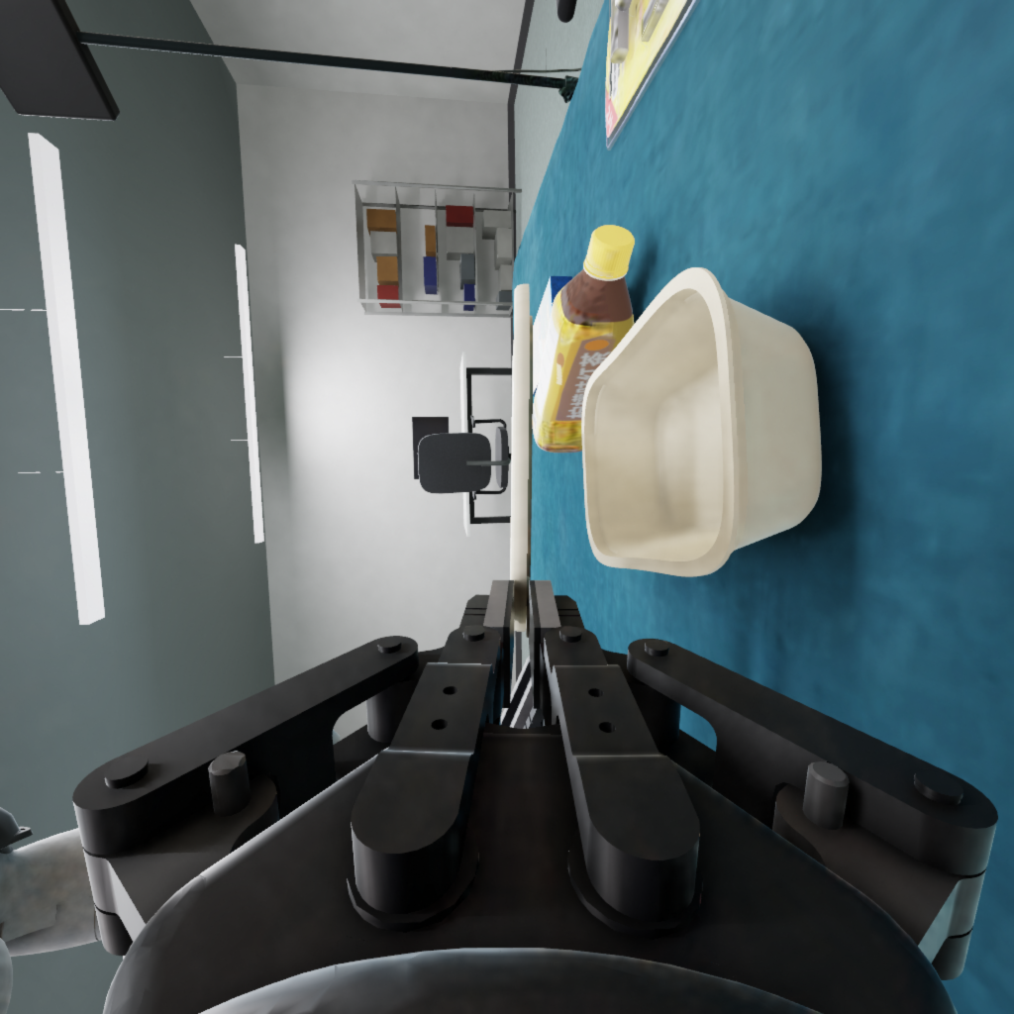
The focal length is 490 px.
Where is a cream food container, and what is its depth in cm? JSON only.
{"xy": [716, 463], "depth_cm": 27.3}
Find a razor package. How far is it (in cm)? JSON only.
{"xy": [637, 25], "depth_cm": 35.8}
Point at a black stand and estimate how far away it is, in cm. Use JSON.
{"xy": [56, 72], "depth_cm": 95.6}
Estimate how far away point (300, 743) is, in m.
0.09
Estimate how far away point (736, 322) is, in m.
0.18
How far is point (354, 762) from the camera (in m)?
0.10
